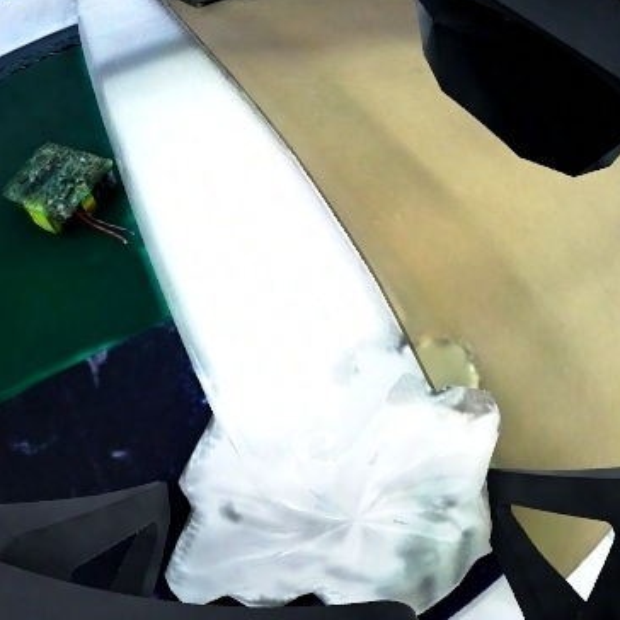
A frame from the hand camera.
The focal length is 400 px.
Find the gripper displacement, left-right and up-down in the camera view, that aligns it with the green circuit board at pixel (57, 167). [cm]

left by 11.4 centimeters, up by 11.8 centimeters

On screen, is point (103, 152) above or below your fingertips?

above

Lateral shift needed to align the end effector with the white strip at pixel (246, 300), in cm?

left by 2.6 centimeters

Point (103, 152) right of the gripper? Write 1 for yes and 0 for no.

0

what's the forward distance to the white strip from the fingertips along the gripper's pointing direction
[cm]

~2.1 centimeters

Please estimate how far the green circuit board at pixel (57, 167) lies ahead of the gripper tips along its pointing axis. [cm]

~5.1 centimeters

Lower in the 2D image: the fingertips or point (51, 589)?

point (51, 589)

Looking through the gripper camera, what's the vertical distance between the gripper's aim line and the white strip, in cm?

up by 6.1 centimeters

